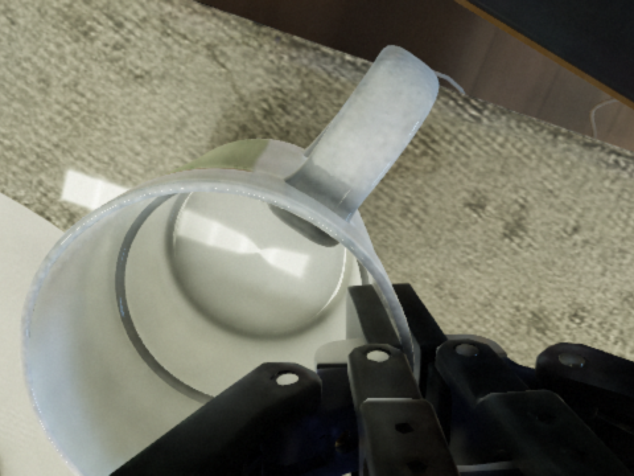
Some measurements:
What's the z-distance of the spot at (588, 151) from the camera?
26.3 centimeters.
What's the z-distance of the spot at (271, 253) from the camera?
22.9 centimeters.
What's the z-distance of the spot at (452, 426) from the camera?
12.3 centimeters.
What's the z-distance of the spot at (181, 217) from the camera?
22.6 centimeters.
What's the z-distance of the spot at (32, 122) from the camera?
26.0 centimeters.
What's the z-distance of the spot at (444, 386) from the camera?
12.9 centimeters.
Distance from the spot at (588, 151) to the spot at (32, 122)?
22.7 centimeters.
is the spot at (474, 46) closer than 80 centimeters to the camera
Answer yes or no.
No.
